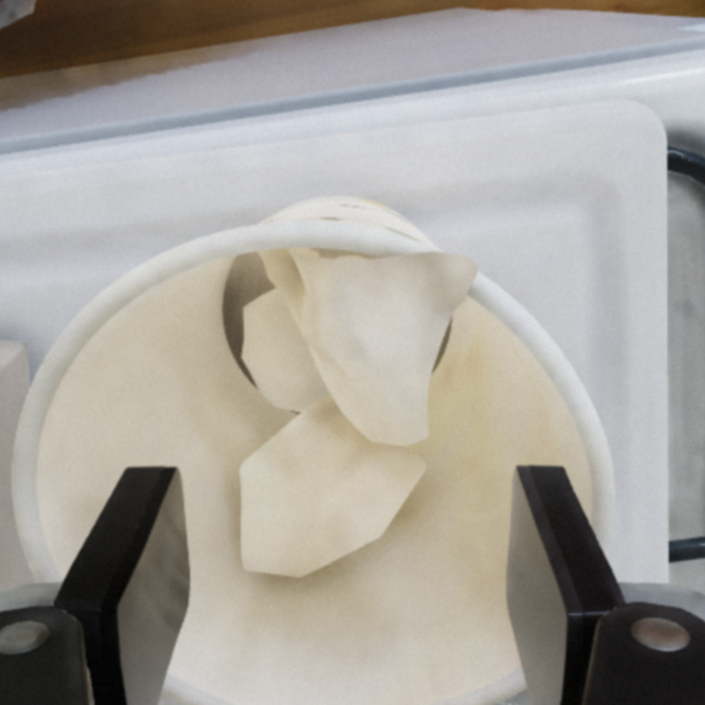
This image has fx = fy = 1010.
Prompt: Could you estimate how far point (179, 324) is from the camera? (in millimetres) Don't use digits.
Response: two hundred twelve millimetres

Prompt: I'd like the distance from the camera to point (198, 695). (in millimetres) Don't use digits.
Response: one hundred sixty-two millimetres

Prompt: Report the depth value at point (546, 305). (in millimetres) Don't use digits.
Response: two hundred fifty-six millimetres

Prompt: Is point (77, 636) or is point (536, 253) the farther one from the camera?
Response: point (536, 253)

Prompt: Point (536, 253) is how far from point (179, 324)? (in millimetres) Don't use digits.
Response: ninety-three millimetres

